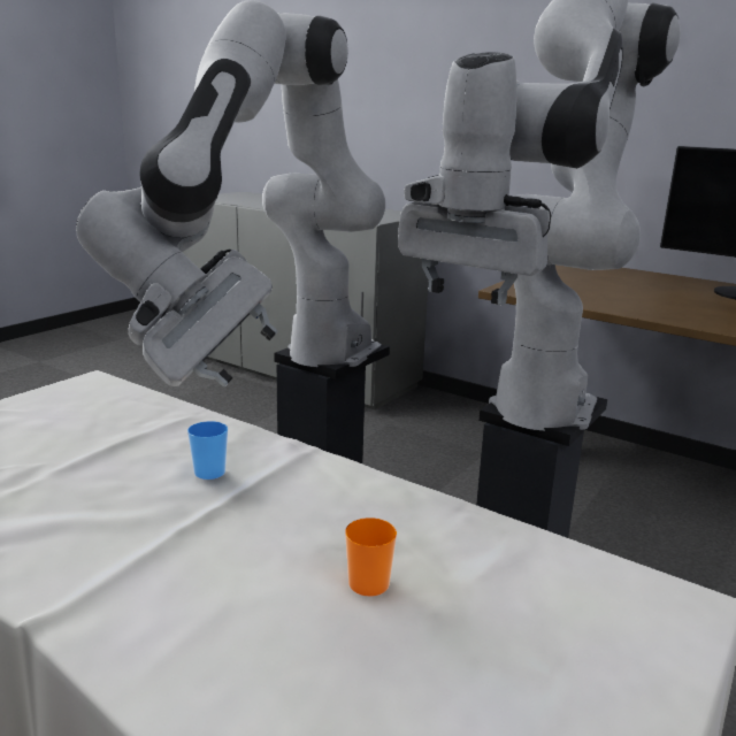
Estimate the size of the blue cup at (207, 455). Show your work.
Physical span ≈ 9.6 cm
Edge pixels: (207, 420), (207, 479)
Span in pixels = 479 - 420 = 59 px
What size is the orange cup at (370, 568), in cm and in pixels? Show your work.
Physical span ≈ 9.7 cm
Edge pixels: (370, 517), (370, 596)
Span in pixels = 596 - 517 = 79 px
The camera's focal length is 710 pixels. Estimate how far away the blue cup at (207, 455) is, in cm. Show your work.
Depth = focal length × physical span / span in pixels = 710 × 9.6 / 59 = 115.5 cm
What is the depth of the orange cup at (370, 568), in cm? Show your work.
Depth = focal length × physical span / span in pixels = 710 × 9.7 / 79 = 87.2 cm
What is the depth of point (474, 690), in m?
0.76
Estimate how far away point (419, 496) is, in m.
1.13
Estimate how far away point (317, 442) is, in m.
1.55
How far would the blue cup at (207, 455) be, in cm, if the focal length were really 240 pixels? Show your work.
Depth = focal length × physical span / span in pixels = 240 × 9.6 / 59 = 39.1 cm
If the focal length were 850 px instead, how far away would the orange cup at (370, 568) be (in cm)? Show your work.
Depth = focal length × physical span / span in pixels = 850 × 9.7 / 79 = 104.4 cm
